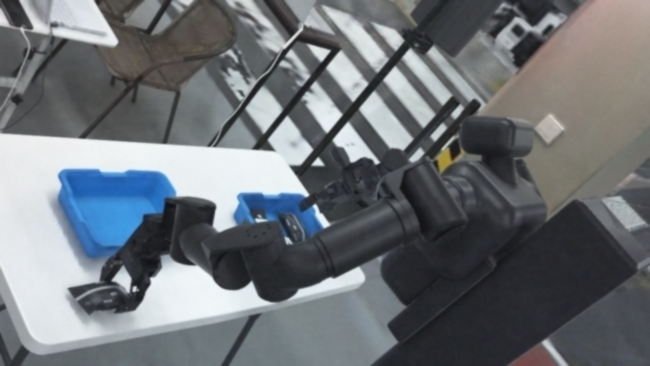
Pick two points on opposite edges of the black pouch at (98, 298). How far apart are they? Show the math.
Real size ≈ 6.7 cm
Edges: (96, 282), (101, 311)
Size in pixels = √((101 − 96)² + (311 − 282)²) = 29 px
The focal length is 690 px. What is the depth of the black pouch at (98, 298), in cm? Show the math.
Distance = focal length × real size ÷ size in pixels = 690 × 6.7 ÷ 29 = 159.4 cm
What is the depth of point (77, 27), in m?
2.342
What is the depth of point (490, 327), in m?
1.316
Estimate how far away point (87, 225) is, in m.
1.534
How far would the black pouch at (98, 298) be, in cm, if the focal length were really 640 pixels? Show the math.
Distance = focal length × real size ÷ size in pixels = 640 × 6.7 ÷ 29 = 147.9 cm
